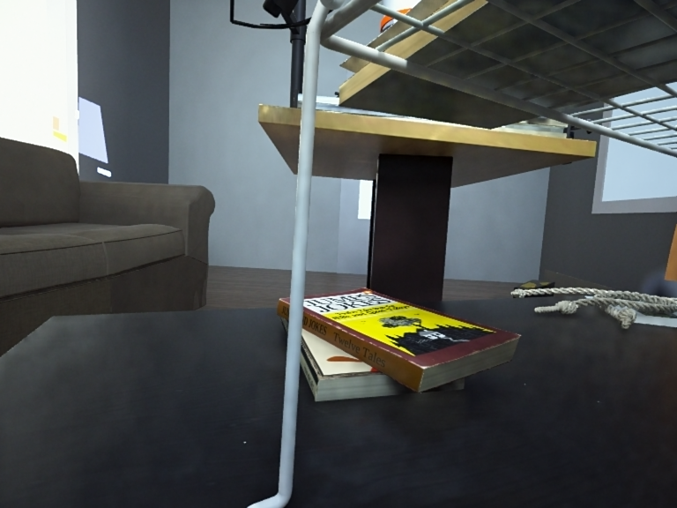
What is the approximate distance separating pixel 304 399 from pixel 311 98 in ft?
0.575

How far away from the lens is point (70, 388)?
23.3 centimetres

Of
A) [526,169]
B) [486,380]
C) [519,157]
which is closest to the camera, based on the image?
[486,380]

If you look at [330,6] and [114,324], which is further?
[114,324]

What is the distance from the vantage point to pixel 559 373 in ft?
0.976

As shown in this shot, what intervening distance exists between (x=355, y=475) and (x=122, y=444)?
0.111m

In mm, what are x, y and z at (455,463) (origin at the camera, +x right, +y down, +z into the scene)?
(55, 99, 179)

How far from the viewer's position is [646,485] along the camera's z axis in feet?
0.560

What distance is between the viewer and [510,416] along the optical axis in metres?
0.226

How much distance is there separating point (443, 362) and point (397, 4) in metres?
0.688

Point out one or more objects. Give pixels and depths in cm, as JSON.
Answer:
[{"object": "beige rope", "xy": [628, 319], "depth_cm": 43.1}, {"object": "white wire shelf rack", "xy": [317, 35], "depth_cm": 13.8}]

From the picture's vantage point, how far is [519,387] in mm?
268

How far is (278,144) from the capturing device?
78.0 centimetres

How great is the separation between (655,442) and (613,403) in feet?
0.148

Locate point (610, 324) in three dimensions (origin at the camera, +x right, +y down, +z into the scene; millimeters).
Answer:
(331, 85, 464)

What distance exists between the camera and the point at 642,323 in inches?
18.39

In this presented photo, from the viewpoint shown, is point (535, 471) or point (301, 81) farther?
point (301, 81)

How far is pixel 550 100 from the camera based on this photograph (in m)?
0.227
